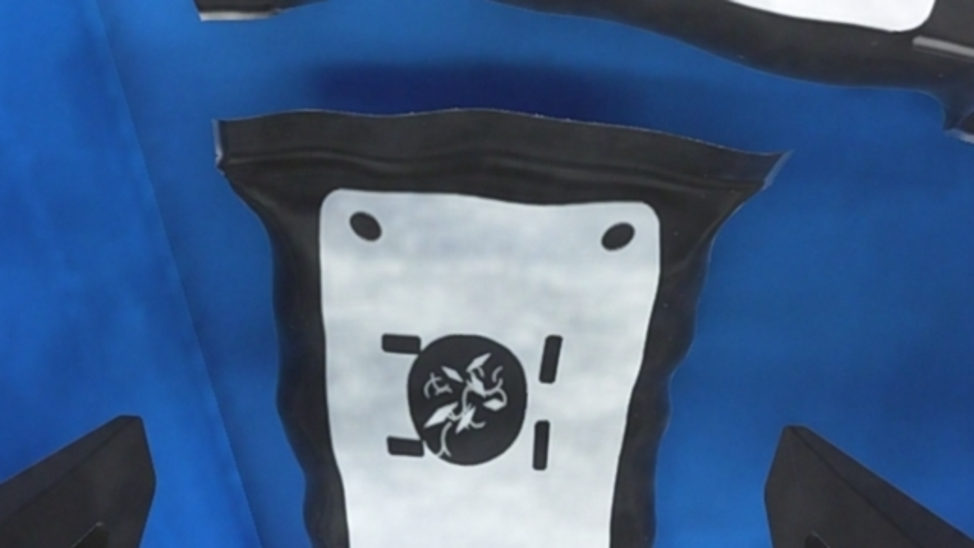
Prompt: How far ahead along the tool axis is the packet @ (531,414) from the TCP? Use a full sentence.
Response: Along the gripper's pointing direction, the packet @ (531,414) lies ahead of the fingertips by 2.3 cm.

Prompt: Relative to the TCP, is the packet @ (531,414) off to the right?
Response: Yes.

Prompt: How far away from the fingertips is the spot at pixel (443,72)? Use a full sentence.
Response: Measured from the fingertips, the spot at pixel (443,72) is 6.4 cm away.

Prompt: Q: lateral offset of the spot at pixel (64,268) from the end effector's fingertips. Use a full sentence.
Response: With respect to the gripper tips, the lateral displacement of the spot at pixel (64,268) is 6.5 cm left.

